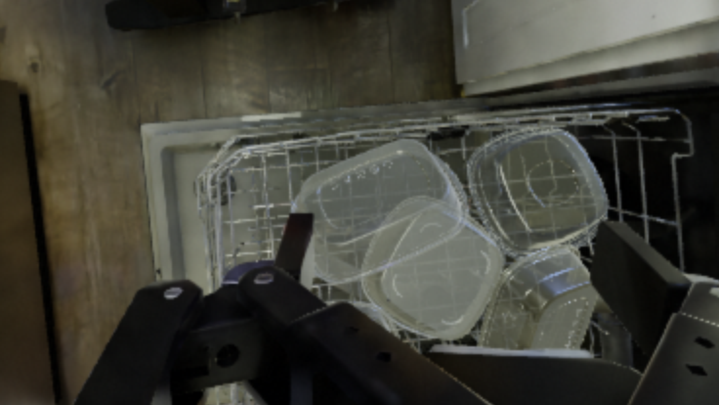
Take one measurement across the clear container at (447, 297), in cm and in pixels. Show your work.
Physical span ≈ 10.9 cm
Endpoints: (422, 254), (467, 332)
Apparent span = √((467 − 422)² + (332 − 254)²) = 90 px
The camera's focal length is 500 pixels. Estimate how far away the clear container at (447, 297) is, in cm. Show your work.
Depth = focal length × physical span ÷ apparent span = 500 × 10.9 ÷ 90 = 60.6 cm
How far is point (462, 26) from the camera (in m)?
1.057
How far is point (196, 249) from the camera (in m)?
1.028
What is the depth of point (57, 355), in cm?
116.9
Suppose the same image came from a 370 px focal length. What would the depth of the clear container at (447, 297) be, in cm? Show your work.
Depth = focal length × physical span ÷ apparent span = 370 × 10.9 ÷ 90 = 44.8 cm
